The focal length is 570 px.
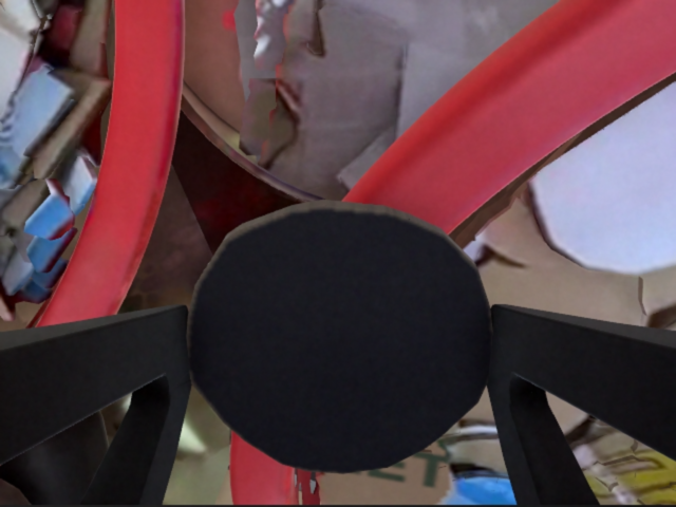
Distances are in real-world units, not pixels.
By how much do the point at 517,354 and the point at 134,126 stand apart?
6.45 inches

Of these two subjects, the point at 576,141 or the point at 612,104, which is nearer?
the point at 612,104

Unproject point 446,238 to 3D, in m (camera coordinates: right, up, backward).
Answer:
(0.018, 0.002, -0.094)

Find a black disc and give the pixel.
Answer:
(372, 354)

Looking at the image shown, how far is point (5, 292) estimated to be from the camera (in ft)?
0.764

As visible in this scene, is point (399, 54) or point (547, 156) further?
point (399, 54)

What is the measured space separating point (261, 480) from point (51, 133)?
15.0 centimetres

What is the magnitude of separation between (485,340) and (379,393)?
2.1cm

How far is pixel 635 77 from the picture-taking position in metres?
0.110

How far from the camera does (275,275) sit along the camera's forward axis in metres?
0.096

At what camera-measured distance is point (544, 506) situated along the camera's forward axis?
2.2cm

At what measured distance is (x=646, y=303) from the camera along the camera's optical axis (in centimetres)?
17.5

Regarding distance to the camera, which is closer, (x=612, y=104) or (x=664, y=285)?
(x=612, y=104)

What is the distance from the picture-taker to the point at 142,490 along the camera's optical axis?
8.0 centimetres

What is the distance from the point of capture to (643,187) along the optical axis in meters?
0.160

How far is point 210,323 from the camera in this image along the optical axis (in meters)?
0.099

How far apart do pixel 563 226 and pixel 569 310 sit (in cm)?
3.9

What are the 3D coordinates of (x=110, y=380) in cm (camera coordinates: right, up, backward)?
(-2.7, -1.5, -6.9)
